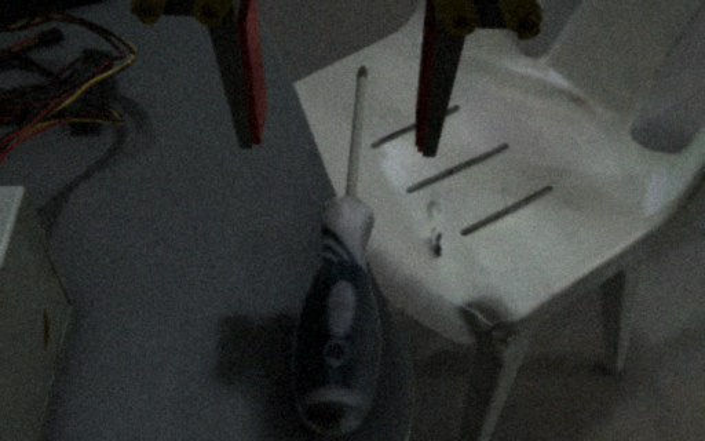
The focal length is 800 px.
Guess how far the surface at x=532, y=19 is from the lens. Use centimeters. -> 23.9 cm
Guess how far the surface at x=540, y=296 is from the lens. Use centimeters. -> 76.1 cm
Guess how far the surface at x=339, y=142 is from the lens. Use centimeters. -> 89.1 cm
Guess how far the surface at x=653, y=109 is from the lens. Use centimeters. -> 154.3 cm
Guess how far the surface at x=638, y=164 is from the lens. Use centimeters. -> 88.2 cm
